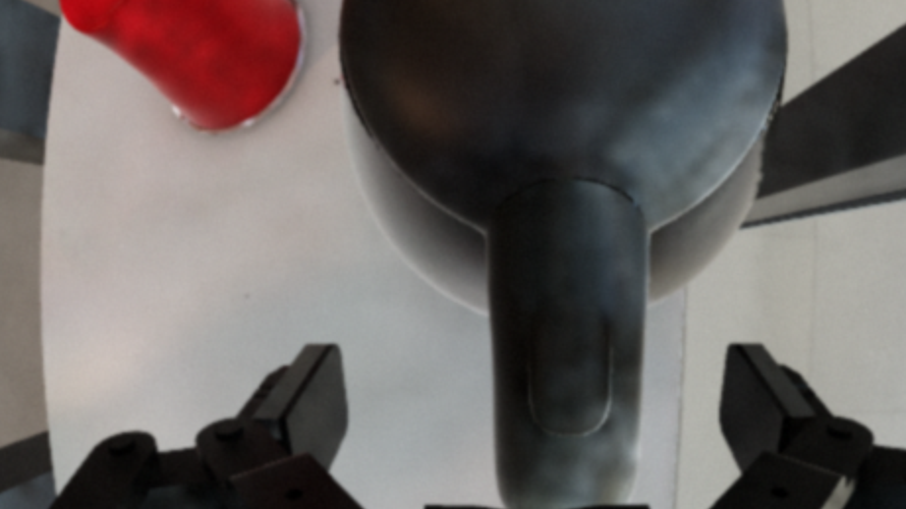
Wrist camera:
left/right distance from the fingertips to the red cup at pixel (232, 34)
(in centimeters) 14.7 centimeters left
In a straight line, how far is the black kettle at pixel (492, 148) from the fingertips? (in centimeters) 5.1 centimeters
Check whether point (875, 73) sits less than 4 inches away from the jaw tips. no
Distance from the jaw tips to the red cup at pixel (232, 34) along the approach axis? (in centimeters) 18.7 centimeters
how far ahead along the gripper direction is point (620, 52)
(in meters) 0.011 meters
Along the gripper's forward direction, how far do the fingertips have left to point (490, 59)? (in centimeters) 1.1 centimeters
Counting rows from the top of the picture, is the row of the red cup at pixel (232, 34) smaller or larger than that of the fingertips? smaller
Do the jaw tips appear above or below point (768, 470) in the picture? above
